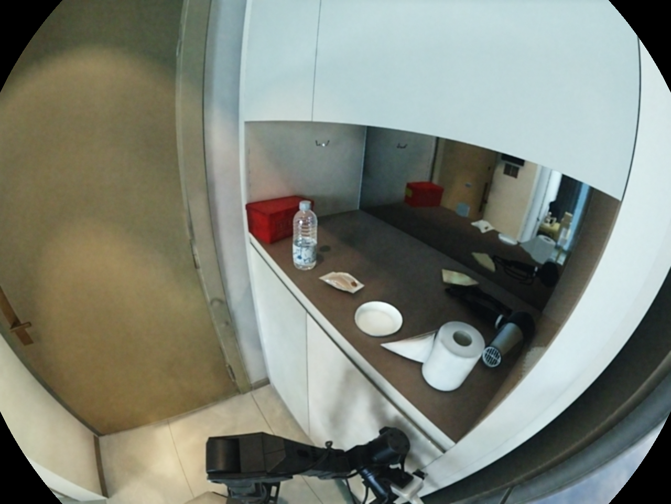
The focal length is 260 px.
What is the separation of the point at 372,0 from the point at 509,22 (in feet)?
0.655

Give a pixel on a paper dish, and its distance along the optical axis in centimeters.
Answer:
(385,317), 56.9 centimeters

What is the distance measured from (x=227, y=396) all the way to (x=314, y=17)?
1.771 meters

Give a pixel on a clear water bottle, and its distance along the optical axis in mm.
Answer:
(309,242), 676 mm

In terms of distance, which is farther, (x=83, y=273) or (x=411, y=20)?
(x=83, y=273)

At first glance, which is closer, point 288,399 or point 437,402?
point 437,402

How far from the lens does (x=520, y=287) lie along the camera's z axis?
25.09 inches

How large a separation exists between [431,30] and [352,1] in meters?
0.166

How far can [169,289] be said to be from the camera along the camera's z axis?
86.1cm

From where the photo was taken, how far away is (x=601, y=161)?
112mm

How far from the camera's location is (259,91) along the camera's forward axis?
57.7 centimetres

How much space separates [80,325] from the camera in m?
0.640

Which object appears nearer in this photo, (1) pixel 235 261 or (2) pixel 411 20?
(2) pixel 411 20

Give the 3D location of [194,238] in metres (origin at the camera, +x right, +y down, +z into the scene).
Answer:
(-0.521, -0.049, 0.846)

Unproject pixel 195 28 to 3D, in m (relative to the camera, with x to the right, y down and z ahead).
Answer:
(-0.439, -0.701, 0.499)

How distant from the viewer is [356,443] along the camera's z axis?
61.1 cm

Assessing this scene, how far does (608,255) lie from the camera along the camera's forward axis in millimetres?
121

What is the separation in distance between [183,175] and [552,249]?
3.809 feet

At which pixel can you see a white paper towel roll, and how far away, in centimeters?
[443,371], 37.8 centimeters

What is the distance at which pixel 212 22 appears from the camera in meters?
0.527

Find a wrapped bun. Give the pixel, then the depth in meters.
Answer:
[342, 280], 0.619 meters
